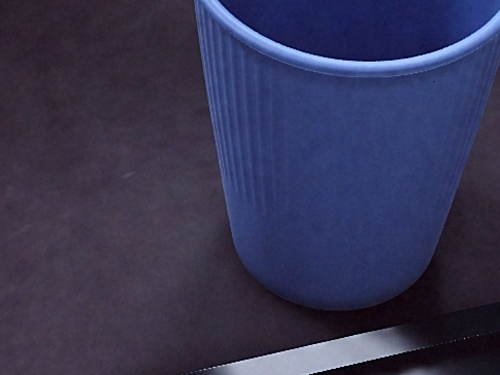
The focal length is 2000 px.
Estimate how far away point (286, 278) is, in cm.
52.8
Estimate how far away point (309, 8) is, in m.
0.536
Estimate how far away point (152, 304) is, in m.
0.536
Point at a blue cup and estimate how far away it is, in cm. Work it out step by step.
Location: (362, 116)
Endpoints: (205, 83), (492, 83)
Size in pixels = 492 − 205 = 287 px
Physical size ≈ 7.0 cm
Depth = focal length × physical size / size in pixels = 2000 × 7.0 / 287 = 48.8 cm
